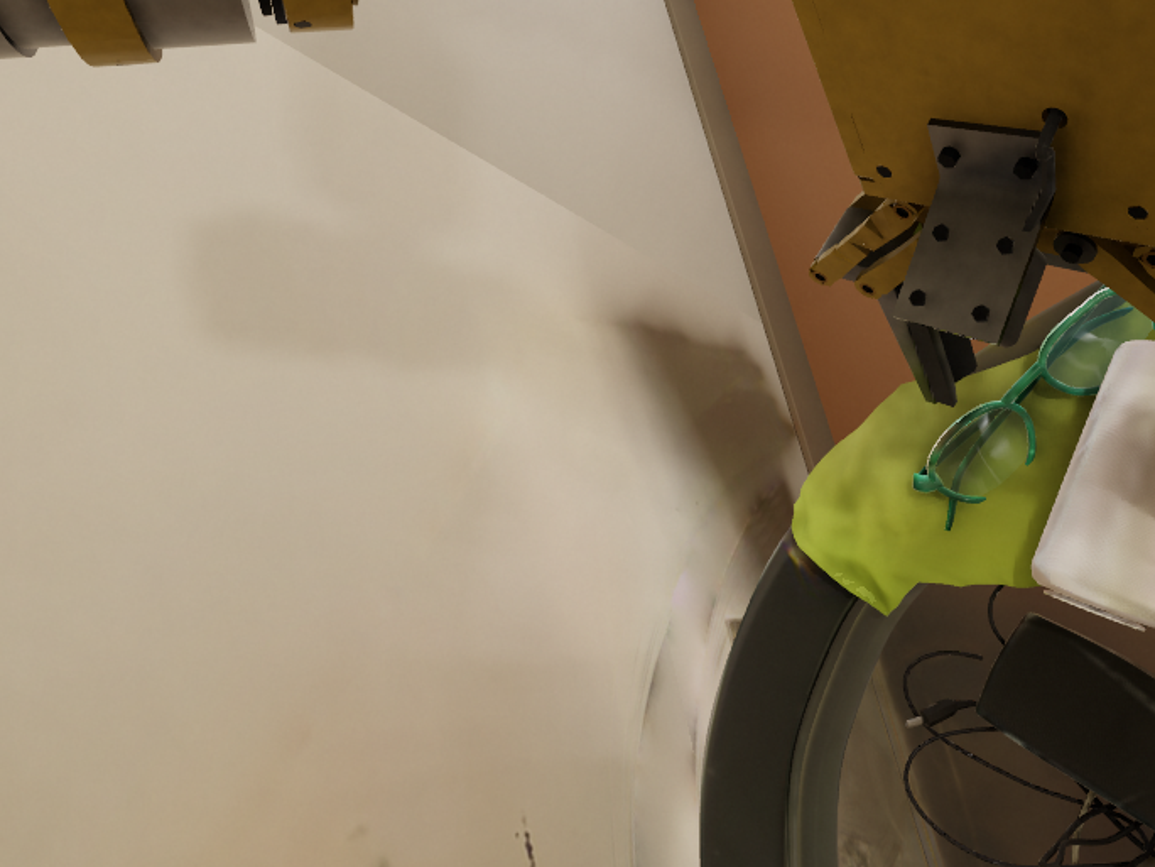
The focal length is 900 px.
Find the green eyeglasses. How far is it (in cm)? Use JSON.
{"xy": [954, 472], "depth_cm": 42.3}
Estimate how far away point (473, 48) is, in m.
0.902
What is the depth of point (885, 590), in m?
0.432
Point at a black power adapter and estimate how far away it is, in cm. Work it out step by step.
Position in the image: (1130, 712)
Opposite edges: (1065, 775), (1135, 662)
Size in pixels = √((1135 - 1065)² + (775 - 662)²) = 133 px
Actual size ≈ 5.4 cm
Distance = focal length · actual size / size in pixels = 900 · 5.4 / 133 = 36.5 cm
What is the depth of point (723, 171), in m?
1.352
